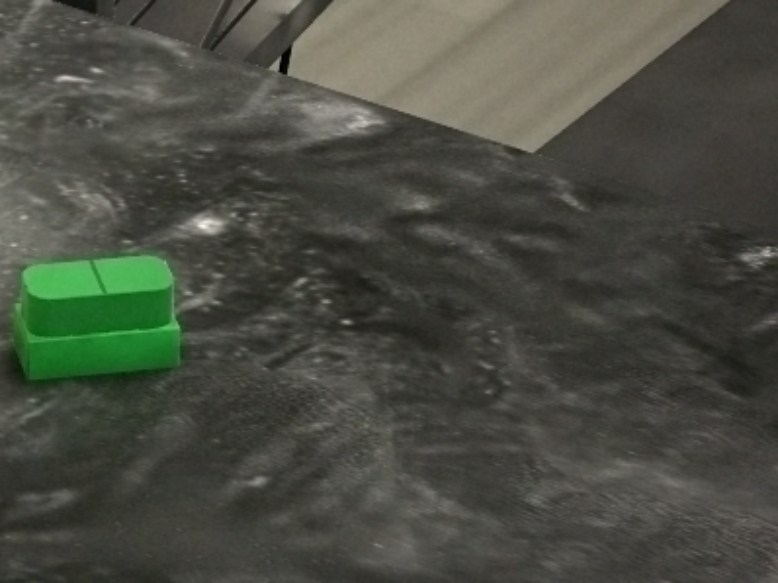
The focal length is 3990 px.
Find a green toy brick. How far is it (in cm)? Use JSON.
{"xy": [129, 315], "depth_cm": 159.7}
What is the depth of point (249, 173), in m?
1.759
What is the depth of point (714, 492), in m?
1.536
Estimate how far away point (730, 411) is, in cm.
158.9
